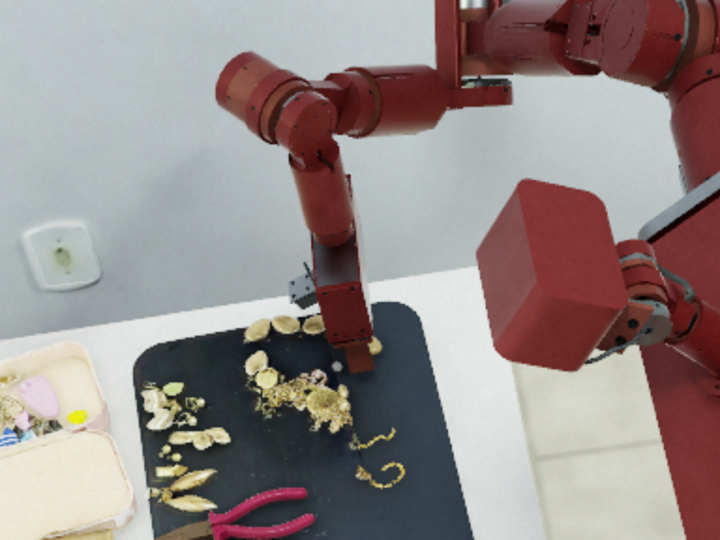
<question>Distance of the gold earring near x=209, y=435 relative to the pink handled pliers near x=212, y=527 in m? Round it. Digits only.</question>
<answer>0.1</answer>
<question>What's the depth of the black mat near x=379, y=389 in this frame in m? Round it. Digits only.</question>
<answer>2.3</answer>
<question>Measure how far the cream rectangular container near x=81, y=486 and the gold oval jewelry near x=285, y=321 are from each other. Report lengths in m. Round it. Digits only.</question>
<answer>0.3</answer>
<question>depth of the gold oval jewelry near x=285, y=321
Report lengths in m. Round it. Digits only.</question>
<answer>2.3</answer>
